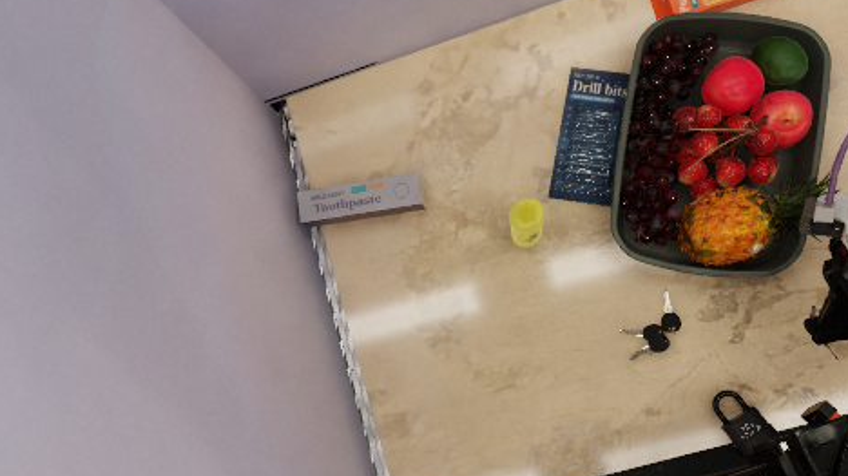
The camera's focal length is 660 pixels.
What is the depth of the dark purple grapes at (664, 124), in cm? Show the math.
Real span ≈ 29.3 cm
Opposite edges: (640, 240), (684, 34)
Span in the image = √((684 − 640)² + (240 − 34)²) = 211 px
Distance from the camera = focal length × real span / span in the image = 660 × 29.3 / 211 = 91.6 cm
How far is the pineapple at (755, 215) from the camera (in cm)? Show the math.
Real span ≈ 8.1 cm
Opposite edges: (751, 188), (760, 249)
Span in the image = √((760 − 751)² + (249 − 188)²) = 62 px
Distance from the camera = focal length × real span / span in the image = 660 × 8.1 / 62 = 86.2 cm
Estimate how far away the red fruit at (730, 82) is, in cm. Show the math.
Real span ≈ 7.4 cm
Opposite edges: (711, 70), (757, 101)
Span in the image = √((757 − 711)² + (101 − 70)²) = 55 px
Distance from the camera = focal length × real span / span in the image = 660 × 7.4 / 55 = 88.8 cm
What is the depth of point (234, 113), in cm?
90.6
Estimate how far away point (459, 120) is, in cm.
102.2
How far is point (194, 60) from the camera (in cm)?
81.5
